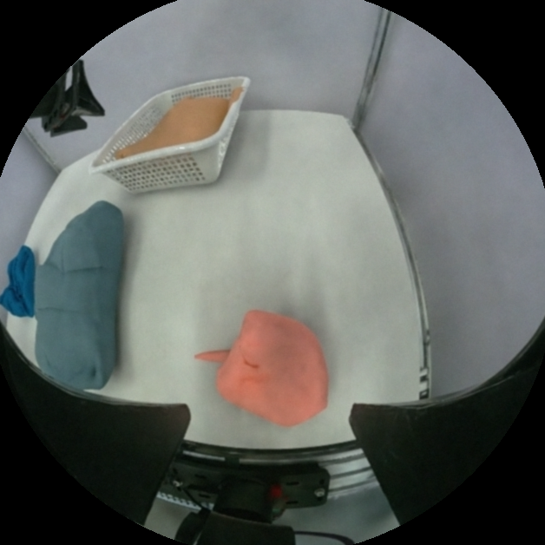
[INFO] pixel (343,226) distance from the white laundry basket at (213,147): 8.5 inches
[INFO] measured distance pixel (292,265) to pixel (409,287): 7.0 inches
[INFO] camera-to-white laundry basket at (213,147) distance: 8.7 inches
